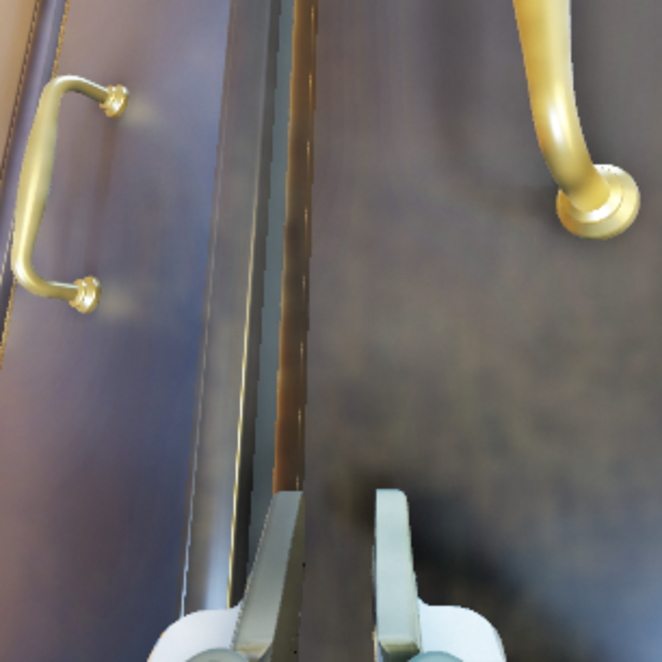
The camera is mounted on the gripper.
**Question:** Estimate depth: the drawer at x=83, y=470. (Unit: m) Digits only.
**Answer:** 0.225

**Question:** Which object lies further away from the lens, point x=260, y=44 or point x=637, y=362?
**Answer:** point x=260, y=44

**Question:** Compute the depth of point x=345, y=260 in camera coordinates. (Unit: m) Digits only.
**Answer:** 0.147

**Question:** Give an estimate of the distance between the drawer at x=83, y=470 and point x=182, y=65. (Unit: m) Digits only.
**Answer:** 0.172

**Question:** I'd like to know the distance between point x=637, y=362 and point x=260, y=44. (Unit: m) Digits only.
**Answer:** 0.176

